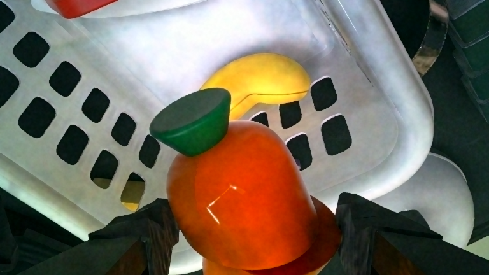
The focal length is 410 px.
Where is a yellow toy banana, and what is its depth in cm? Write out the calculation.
Pixel: (248, 79)
Edges: (245, 56), (260, 102)
Size in the image = √((260 − 245)² + (102 − 56)²) = 48 px
Real size ≈ 3.1 cm
Distance from the camera = focal length × real size / size in the image = 410 × 3.1 / 48 = 26.5 cm
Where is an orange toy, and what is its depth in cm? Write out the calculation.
Pixel: (258, 194)
Edges: (193, 92), (268, 268)
Size in the image = √((268 − 193)² + (268 − 92)²) = 191 px
Real size ≈ 4.8 cm
Distance from the camera = focal length × real size / size in the image = 410 × 4.8 / 191 = 10.3 cm
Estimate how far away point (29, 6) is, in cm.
25.5
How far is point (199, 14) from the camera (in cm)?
26.3
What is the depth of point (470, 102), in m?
0.31
